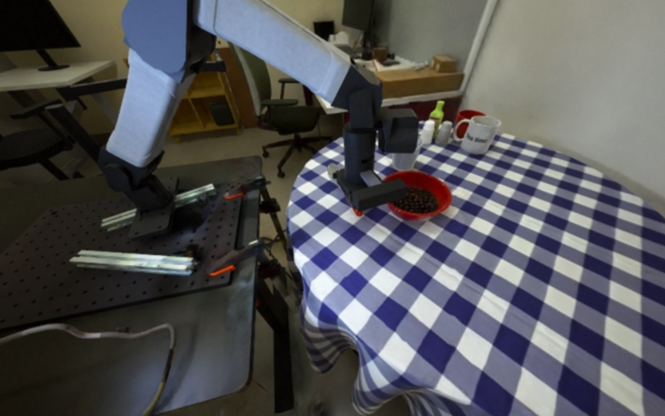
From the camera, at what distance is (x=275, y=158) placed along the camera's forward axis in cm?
217.9

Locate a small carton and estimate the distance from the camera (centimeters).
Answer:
(441,62), 112.6 centimeters

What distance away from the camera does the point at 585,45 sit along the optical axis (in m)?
0.685

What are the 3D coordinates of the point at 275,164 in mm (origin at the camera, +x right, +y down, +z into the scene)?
(-545, -415, 2104)

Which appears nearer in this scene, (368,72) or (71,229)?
(368,72)

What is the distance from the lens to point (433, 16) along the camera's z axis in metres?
1.263

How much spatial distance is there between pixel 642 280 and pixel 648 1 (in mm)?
756

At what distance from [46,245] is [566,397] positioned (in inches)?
37.00

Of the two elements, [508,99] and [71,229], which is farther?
[508,99]

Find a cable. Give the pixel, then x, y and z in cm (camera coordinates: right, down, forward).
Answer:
(171, 353), at (-22.0, 20.1, 29.6)

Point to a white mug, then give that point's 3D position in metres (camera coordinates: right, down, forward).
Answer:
(486, 133), at (0.472, -0.226, 0.646)

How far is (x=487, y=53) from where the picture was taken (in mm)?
1015

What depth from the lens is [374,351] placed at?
1.053 ft

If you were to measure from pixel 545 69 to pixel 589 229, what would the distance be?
703mm

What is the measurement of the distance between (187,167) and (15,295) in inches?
16.21

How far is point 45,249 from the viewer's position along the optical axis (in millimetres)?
456

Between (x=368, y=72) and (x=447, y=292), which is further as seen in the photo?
(x=447, y=292)

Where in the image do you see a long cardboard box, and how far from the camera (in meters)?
(418, 78), 1.095 meters

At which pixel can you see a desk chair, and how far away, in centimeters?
(283, 115), 184.3 centimeters

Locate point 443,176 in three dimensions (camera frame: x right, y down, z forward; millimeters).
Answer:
(329, -91, 624)

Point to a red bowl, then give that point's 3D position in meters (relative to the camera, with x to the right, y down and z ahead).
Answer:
(430, 180), at (0.250, -0.067, 0.538)

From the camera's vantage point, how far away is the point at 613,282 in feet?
1.218

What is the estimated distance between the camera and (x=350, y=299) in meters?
0.379
